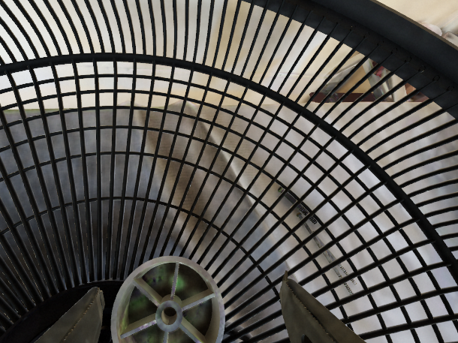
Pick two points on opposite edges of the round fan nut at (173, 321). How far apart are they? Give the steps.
Real size ≈ 5.3 cm
Edge pixels: (111, 321), (225, 321)
Size in the image = 225 - 111 = 114 px
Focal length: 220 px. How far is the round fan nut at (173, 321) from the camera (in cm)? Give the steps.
Depth = focal length * real size / size in the image = 220 * 5.3 / 114 = 10.2 cm
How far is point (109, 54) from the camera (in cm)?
14.2
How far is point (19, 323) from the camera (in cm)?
11.2
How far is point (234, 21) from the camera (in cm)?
11.9
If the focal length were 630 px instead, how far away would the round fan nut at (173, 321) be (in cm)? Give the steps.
Depth = focal length * real size / size in the image = 630 * 5.3 / 114 = 29.3 cm
